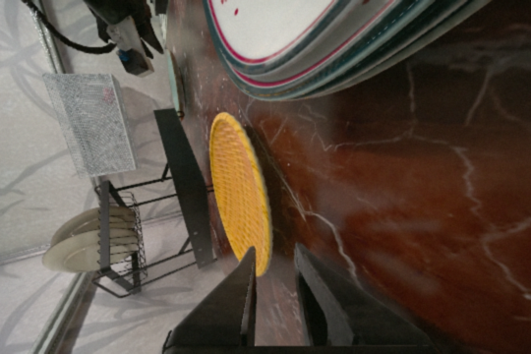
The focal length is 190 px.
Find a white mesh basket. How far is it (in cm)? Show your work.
Location: (116, 83)
Endpoints: (79, 73), (104, 174)
Size in the image = sqrt((104 - 79)**2 + (174 - 73)**2) = 104 px
True size ~ 36.0 cm
Distance from the camera = focal length * true size / size in the image = 190 * 36.0 / 104 = 65.8 cm
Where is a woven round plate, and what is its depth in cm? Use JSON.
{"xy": [235, 210], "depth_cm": 26.3}
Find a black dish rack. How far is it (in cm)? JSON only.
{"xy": [180, 169], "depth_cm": 35.0}
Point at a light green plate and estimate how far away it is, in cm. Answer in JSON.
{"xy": [177, 73], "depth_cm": 49.1}
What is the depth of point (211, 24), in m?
0.12
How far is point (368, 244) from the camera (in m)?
0.10
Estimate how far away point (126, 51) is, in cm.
33.3
